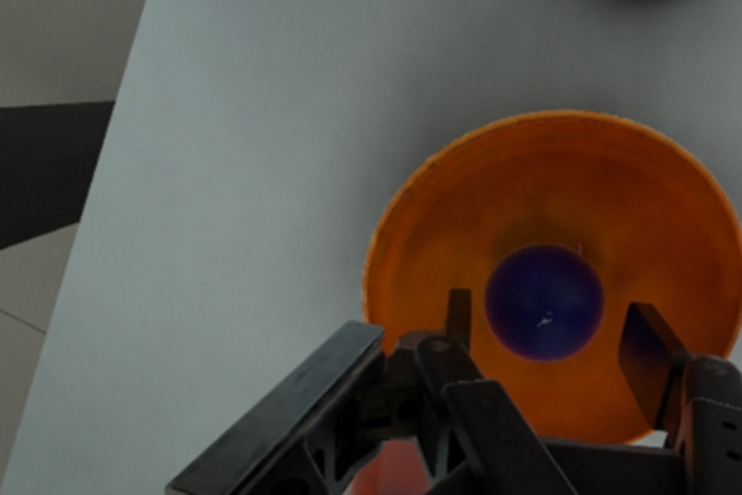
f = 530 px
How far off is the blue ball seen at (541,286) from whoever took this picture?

About 16.9 centimeters.

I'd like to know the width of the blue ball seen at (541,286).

Approximately 4.0 centimeters.

